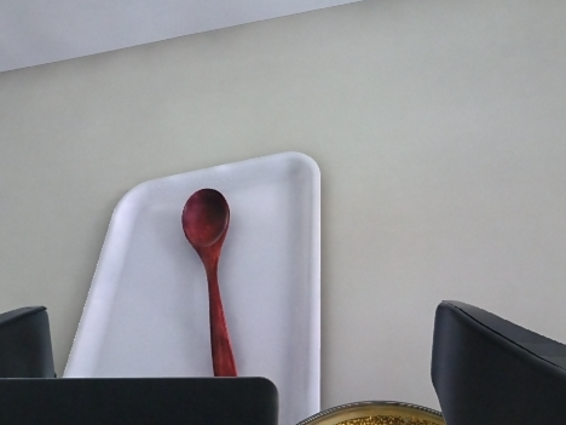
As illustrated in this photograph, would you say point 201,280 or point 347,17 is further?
point 347,17

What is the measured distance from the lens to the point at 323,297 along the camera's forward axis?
340 mm

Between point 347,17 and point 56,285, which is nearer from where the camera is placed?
point 56,285

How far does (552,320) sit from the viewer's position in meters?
0.281

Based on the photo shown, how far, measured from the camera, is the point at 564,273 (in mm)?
294

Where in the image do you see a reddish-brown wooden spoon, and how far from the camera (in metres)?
(198, 212), 0.408 metres

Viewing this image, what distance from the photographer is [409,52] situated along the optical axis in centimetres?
45.7

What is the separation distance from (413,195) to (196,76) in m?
0.303

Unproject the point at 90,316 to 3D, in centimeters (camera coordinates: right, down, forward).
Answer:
(-15.2, 8.2, 38.6)

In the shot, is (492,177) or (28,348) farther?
(492,177)

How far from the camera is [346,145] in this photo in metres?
0.415

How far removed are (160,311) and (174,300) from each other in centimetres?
1.4

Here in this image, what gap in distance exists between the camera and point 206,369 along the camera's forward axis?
0.335 m

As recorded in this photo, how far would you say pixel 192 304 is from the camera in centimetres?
37.0

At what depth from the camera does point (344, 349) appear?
1.028 ft

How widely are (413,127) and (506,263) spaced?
0.142 metres

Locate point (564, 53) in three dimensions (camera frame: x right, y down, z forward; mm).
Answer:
(227, -128, 394)

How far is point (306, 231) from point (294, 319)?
6.8 centimetres
